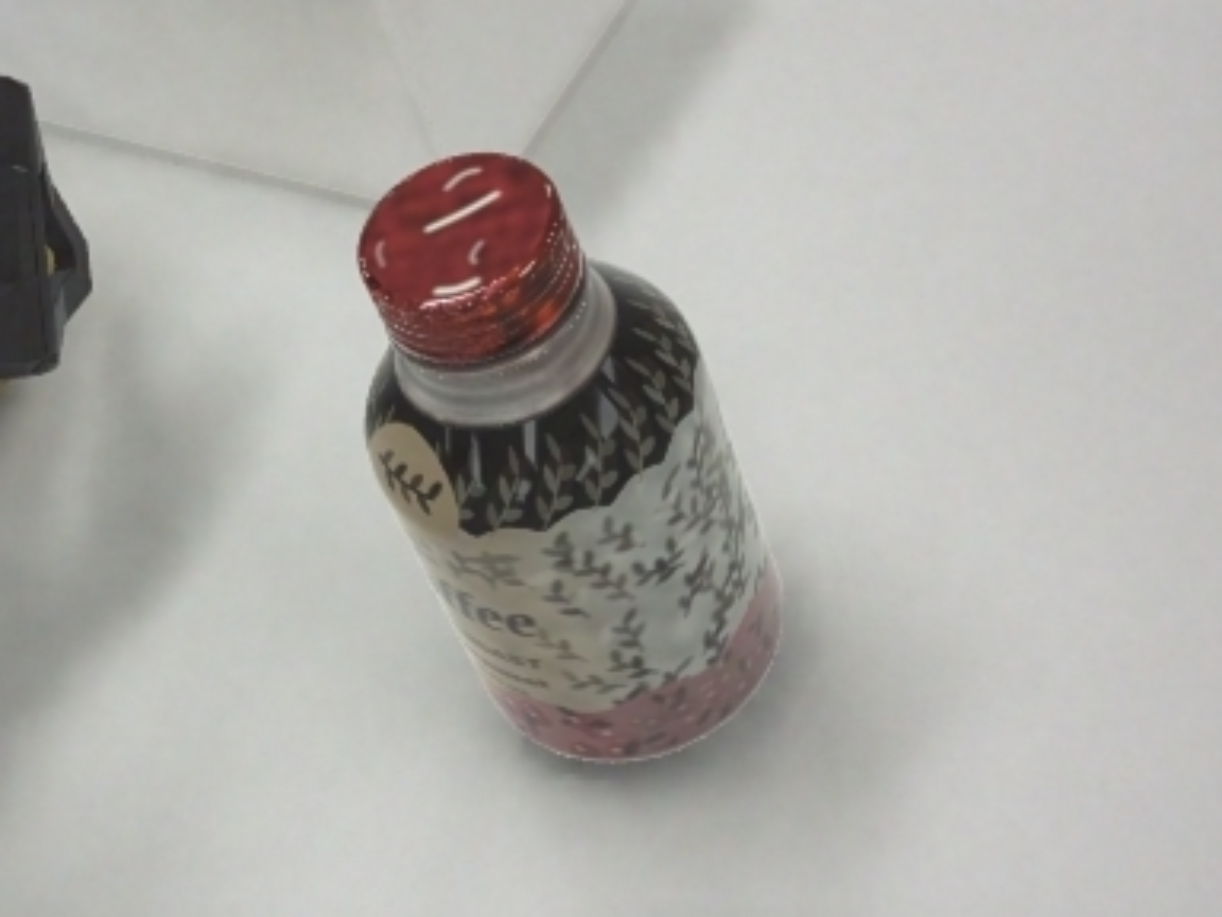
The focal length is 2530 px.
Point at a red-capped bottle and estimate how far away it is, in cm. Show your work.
Location: (615, 558)
Edges: (430, 582), (737, 458)
Apparent size = sqrt((737 - 430)^2 + (582 - 458)^2) = 331 px
True size: about 6.2 cm
Distance = focal length * true size / apparent size = 2530 * 6.2 / 331 = 47.4 cm
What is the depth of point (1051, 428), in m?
0.536
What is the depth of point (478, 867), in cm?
51.3
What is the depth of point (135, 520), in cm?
60.2
